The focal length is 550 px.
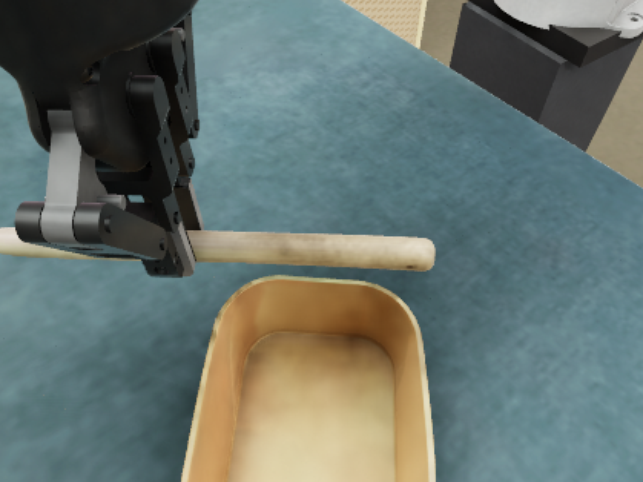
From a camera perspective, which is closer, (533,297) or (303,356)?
(303,356)

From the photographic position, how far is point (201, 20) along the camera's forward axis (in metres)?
0.602

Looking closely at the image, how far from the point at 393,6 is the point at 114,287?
1318 millimetres

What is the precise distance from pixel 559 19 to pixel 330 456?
0.473 m

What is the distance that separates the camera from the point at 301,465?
0.994 ft

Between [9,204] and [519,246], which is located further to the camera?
[9,204]

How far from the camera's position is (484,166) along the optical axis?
0.458m

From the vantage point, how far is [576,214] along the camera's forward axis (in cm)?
42.6

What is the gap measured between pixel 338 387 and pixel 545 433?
0.401 feet

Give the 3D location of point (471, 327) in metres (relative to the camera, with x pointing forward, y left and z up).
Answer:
(0.365, -0.099, -0.057)

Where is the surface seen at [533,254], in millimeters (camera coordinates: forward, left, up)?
(402, -153, -10)

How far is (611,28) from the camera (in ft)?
1.784

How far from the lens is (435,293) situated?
0.381 meters

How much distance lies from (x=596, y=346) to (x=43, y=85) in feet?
1.136

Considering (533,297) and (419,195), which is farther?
(419,195)

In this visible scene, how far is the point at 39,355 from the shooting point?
13.85 inches

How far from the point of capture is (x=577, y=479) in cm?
30.6
